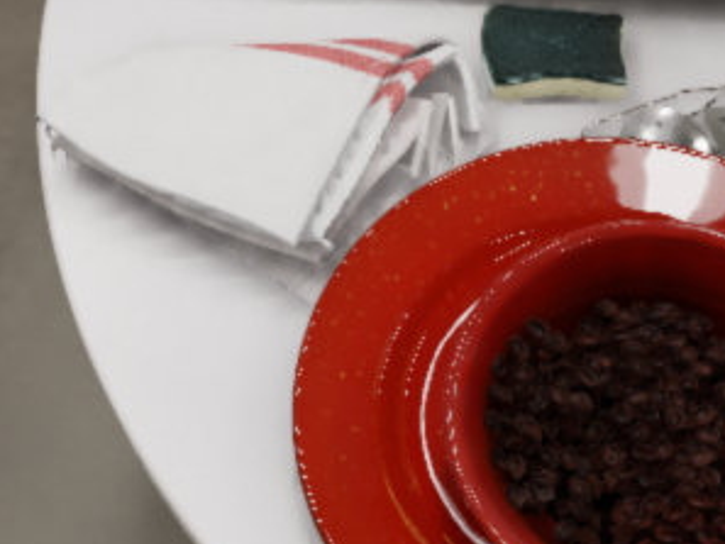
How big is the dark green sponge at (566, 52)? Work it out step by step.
Actual size: about 6.6 cm
Endpoints: (481, 52), (622, 52)
Size in the image = 622 - 481 = 141 px
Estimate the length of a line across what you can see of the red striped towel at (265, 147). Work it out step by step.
Actual size: about 11.4 cm
Endpoints: (261, 44), (271, 280)
Size in the image = sqrt((271 - 261)^2 + (280 - 44)^2) = 236 px
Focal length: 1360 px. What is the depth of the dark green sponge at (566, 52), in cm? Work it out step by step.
Distance from the camera = focal length * actual size / size in the image = 1360 * 6.6 / 141 = 63.7 cm
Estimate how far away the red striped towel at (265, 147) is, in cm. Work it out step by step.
Distance from the camera = focal length * actual size / size in the image = 1360 * 11.4 / 236 = 65.7 cm
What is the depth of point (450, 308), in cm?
59.7
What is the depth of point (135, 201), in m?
0.650
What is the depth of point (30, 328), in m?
1.471
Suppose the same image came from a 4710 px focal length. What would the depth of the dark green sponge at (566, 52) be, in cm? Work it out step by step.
Distance from the camera = focal length * actual size / size in the image = 4710 * 6.6 / 141 = 220.5 cm
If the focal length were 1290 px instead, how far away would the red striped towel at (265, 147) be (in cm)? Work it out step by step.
Distance from the camera = focal length * actual size / size in the image = 1290 * 11.4 / 236 = 62.3 cm
